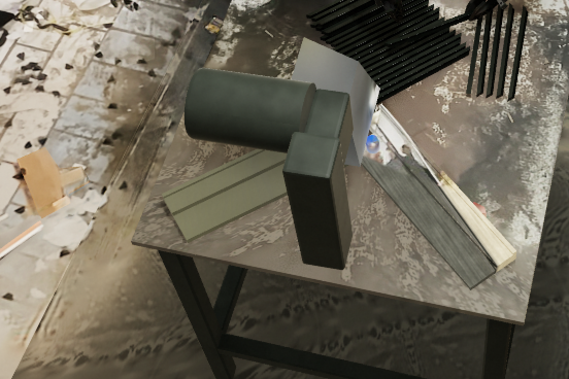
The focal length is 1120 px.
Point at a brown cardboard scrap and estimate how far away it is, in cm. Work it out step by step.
Position in the image: (46, 175)
Edge pixels: (28, 189), (73, 166)
Apparent size = sqrt((73 - 28)^2 + (189 - 166)^2) = 51 px
True size: about 13.5 cm
Depth = focal length * true size / apparent size = 1120 * 13.5 / 51 = 296.5 cm
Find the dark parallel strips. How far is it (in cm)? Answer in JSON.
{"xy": [342, 28], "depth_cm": 232.3}
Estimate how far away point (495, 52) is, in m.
2.263
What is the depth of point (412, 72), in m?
2.251
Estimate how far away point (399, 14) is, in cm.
220.0
